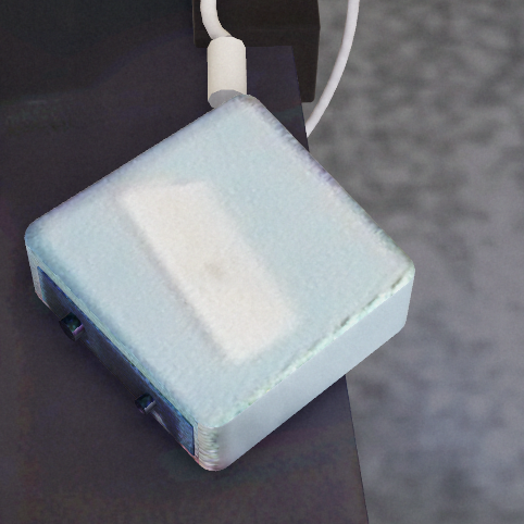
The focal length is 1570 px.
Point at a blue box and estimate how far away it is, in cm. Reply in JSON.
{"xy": [284, 275], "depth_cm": 64.1}
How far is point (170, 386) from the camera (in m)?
0.612
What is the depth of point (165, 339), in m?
0.622
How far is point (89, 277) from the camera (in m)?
0.632
